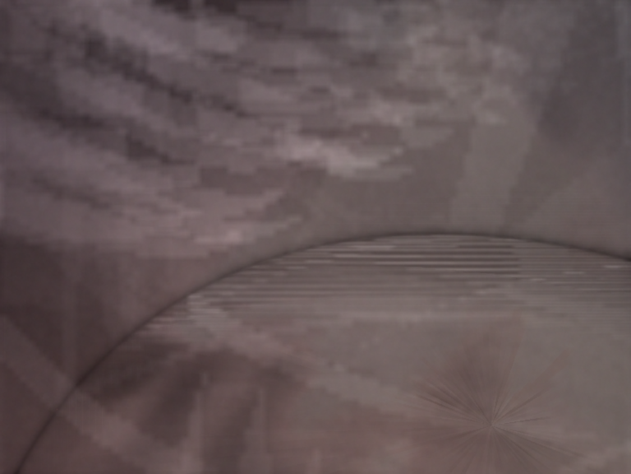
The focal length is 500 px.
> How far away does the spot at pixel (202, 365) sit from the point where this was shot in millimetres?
192
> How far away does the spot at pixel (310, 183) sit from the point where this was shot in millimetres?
278
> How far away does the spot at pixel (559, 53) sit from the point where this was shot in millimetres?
259
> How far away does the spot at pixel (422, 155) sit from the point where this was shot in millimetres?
284
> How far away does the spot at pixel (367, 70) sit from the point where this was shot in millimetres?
275
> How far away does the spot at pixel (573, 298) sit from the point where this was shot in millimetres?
223
